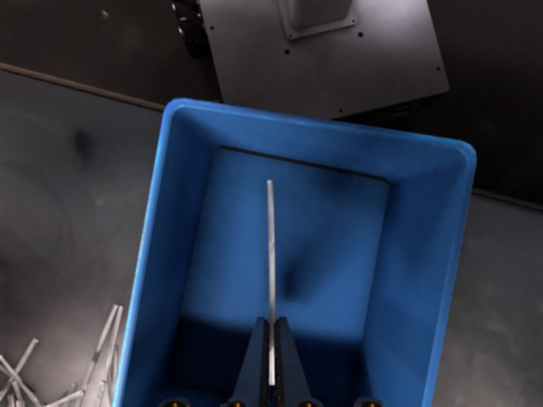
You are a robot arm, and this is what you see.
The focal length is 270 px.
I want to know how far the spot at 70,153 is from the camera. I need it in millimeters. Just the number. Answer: 193
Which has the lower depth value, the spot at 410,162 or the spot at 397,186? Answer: spot at 410,162
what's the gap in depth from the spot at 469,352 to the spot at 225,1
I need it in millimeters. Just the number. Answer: 474
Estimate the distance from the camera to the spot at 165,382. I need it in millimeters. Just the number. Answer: 177
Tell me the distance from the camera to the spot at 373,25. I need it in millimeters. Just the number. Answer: 663
